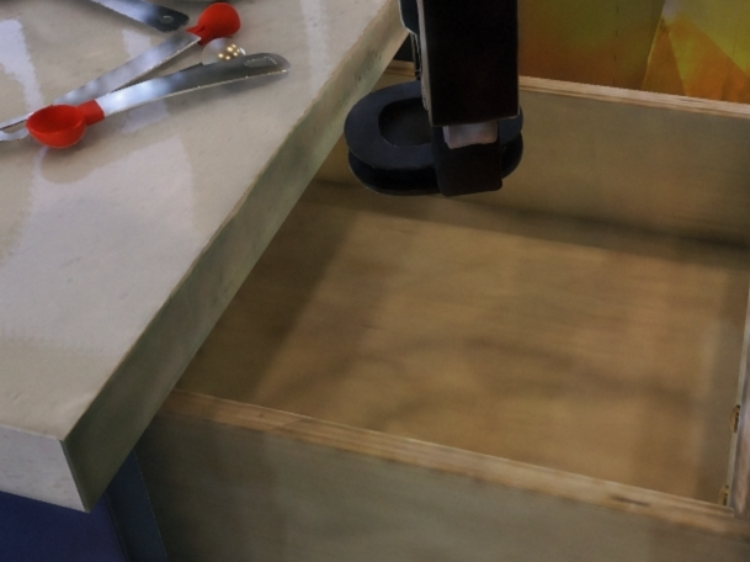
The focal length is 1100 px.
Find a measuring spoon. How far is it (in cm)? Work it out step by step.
Position in the image: (59, 125)
Endpoints: (29, 134), (290, 64)
Size in the image = √((290 − 29)² + (134 − 64)²) = 270 px
Physical size ≈ 11.4 cm
Depth = focal length × physical size / size in the image = 1100 × 11.4 / 270 = 46.4 cm
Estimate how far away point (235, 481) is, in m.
0.436
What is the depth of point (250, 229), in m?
0.435
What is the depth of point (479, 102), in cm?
31.9
